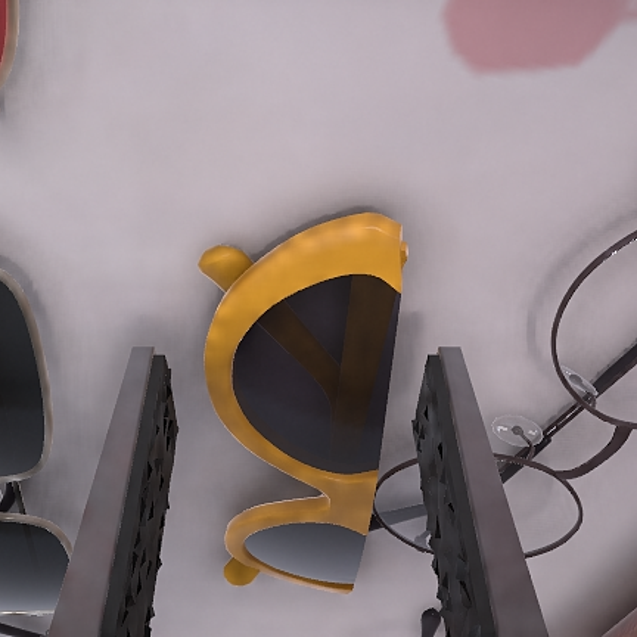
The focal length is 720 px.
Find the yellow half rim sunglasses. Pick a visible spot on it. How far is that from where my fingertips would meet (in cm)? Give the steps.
Where the fingertips would meet: at (296, 391), depth ≈ 13.9 cm
Yellow half rim sunglasses: at (294, 401), depth ≈ 14.8 cm
Forward = object depth - fingertip depth = 14.8 - 13.9 = 0.9 cm
Right of the fingertips ≈ 0.0 cm
Down from the fingertips ≈ 0.3 cm
Distance = √(forward² + right² + down²) = √(0.9² + 0.0² + 0.3²) = 0.9 cm
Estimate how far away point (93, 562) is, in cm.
10.1
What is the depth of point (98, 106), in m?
0.117
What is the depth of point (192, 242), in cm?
13.7
